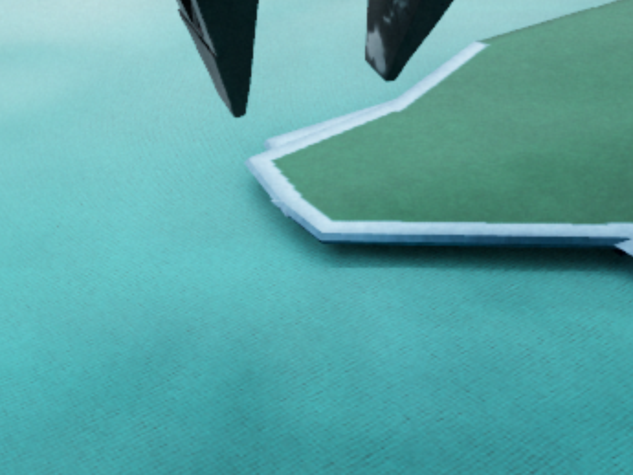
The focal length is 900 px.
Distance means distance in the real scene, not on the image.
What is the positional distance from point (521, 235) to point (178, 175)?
0.400ft

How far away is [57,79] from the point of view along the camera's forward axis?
0.401 m

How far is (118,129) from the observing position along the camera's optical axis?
1.174 ft

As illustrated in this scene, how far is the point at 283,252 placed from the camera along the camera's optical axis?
0.286 meters

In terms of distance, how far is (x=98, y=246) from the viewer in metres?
0.286

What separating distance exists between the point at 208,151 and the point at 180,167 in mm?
16

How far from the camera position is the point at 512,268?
281 millimetres

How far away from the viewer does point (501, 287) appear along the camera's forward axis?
273mm

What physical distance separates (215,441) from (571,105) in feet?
0.682

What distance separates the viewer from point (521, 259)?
28.5 cm

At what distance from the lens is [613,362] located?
24.7 centimetres

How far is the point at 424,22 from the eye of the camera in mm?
258

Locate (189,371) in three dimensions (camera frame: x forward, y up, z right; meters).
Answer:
(0.238, -0.035, -0.034)

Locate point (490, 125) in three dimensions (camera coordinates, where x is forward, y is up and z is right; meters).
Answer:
(0.342, 0.042, 0.063)

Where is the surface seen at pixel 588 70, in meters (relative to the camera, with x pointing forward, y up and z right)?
(0.385, 0.069, 0.110)

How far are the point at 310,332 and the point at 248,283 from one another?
29mm
